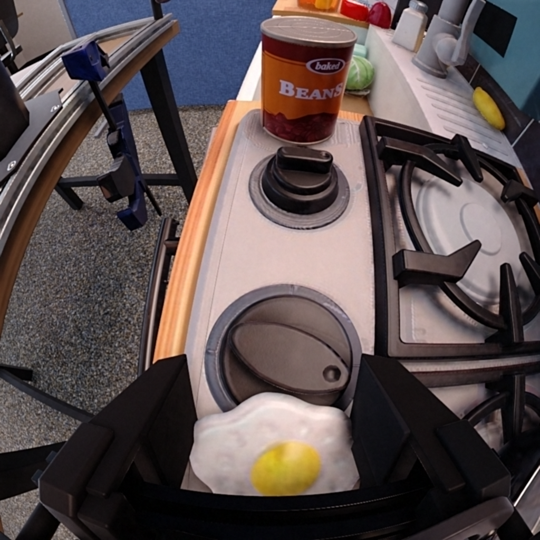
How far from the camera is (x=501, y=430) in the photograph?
0.246 ft

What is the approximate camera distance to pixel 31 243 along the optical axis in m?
0.71

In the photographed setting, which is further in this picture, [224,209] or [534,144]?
[534,144]

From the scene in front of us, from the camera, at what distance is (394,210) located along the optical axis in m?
0.12

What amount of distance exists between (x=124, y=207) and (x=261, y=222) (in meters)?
0.82

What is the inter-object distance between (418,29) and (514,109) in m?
0.17

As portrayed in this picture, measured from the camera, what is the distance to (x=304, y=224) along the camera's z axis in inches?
4.46

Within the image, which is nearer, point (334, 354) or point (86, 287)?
point (334, 354)

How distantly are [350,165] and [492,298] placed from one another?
0.10 metres

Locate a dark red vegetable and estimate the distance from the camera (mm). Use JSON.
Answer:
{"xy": [382, 16], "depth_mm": 257}

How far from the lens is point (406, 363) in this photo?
93 millimetres

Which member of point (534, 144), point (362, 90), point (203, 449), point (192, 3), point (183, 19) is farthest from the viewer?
point (183, 19)

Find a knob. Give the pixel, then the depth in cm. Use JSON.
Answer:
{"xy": [314, 176], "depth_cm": 10.8}

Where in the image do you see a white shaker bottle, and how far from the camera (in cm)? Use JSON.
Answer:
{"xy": [413, 26], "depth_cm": 21.0}

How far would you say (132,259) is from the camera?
695mm

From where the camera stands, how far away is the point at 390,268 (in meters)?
0.10

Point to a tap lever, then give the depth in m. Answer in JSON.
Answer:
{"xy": [444, 49], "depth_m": 0.168}

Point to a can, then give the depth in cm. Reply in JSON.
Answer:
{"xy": [319, 56], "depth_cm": 8.4}

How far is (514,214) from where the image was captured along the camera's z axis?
0.413 ft

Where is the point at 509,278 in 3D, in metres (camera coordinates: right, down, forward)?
(0.109, 0.004, 0.087)

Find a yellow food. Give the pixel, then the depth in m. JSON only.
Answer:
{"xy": [485, 100], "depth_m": 0.178}

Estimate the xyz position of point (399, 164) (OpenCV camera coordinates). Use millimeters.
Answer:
(67, -54, 120)

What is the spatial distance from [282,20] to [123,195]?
0.569ft
